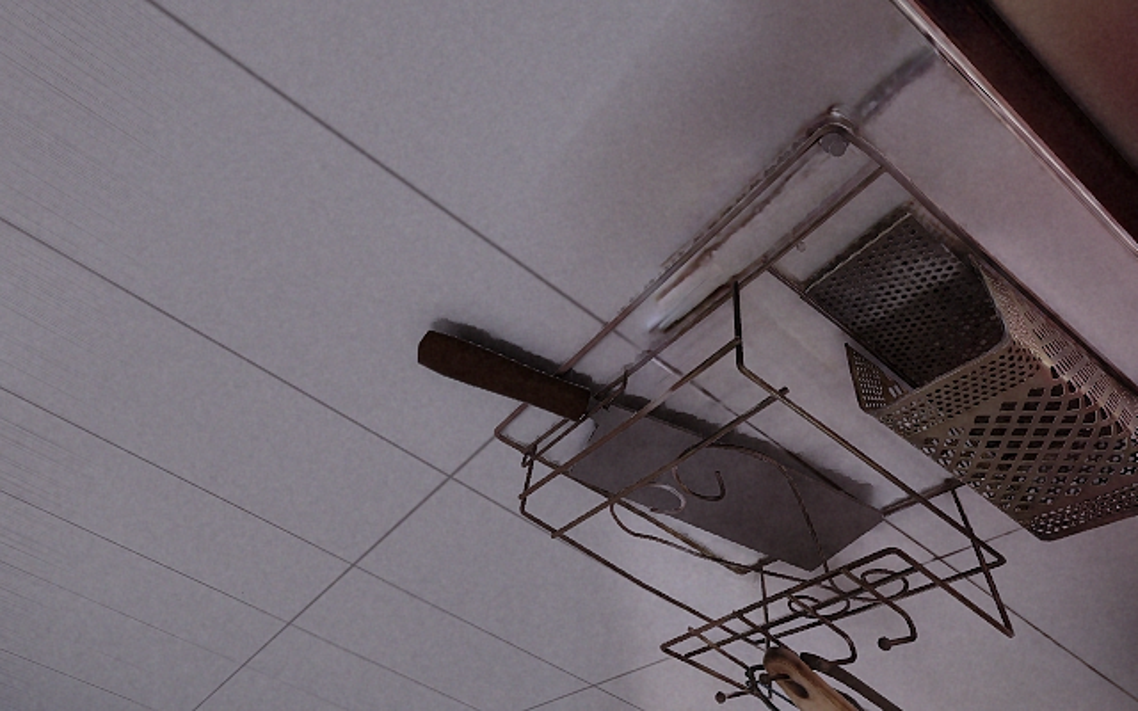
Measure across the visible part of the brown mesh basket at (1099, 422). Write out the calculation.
Real span ≈ 18.7 cm
Edges: (839, 264), (1130, 518)
Apparent span = √((1130 − 839)² + (518 − 264)²) = 386 px
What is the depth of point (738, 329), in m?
0.30
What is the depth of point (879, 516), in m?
0.40
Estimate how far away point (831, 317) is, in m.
0.33
